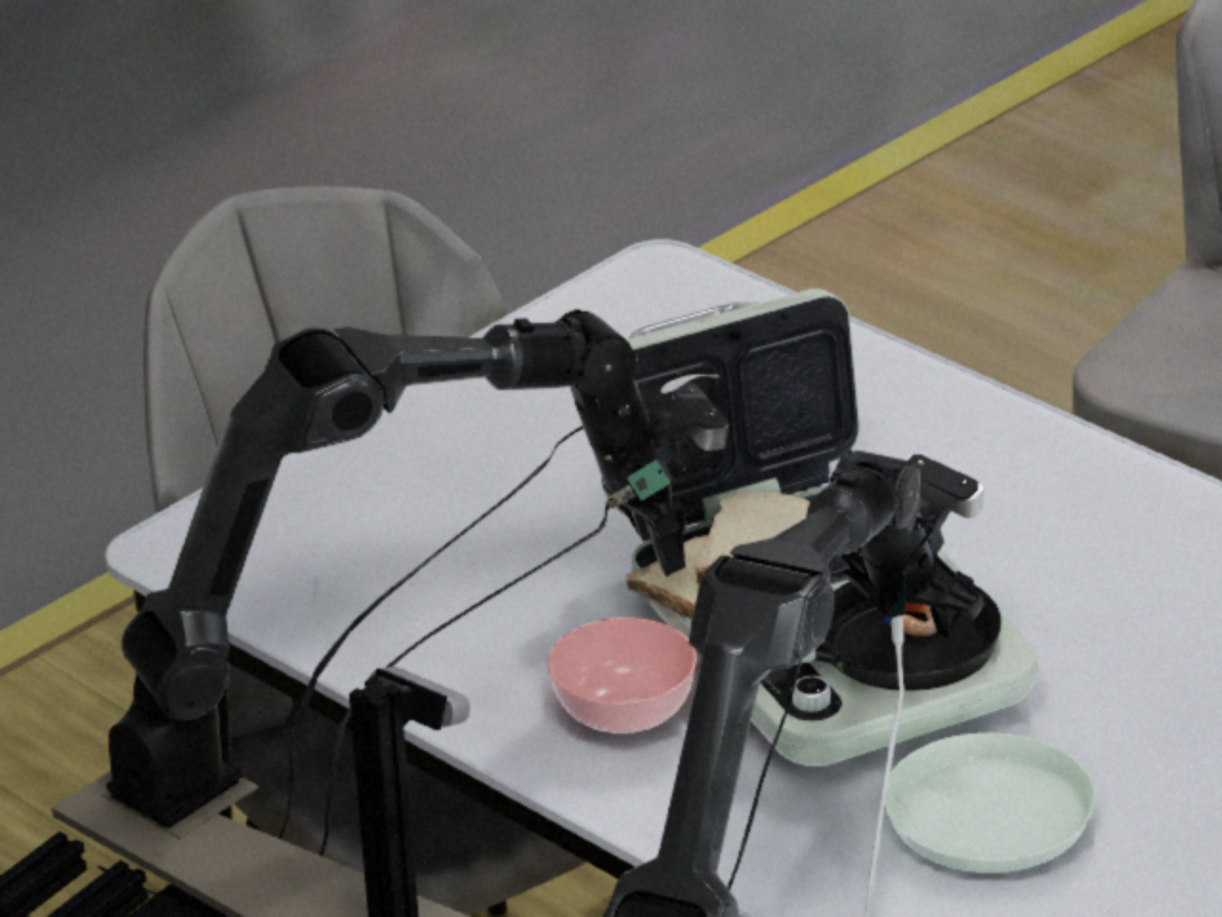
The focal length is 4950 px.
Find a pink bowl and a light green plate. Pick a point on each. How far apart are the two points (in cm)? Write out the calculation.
Pink bowl: at (589, 696), depth ≈ 440.1 cm
Light green plate: at (951, 797), depth ≈ 426.5 cm
Offset in the image plane ≈ 32.3 cm
Depth offset = 440.1 - 426.5 = 13.6 cm
Total distance = sqrt(offset in the image plane^2 + depth offset^2) = sqrt(32.3^2 + 13.6^2) = 35.0 cm
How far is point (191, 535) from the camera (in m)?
4.209
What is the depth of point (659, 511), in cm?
432.6
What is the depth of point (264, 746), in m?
4.854
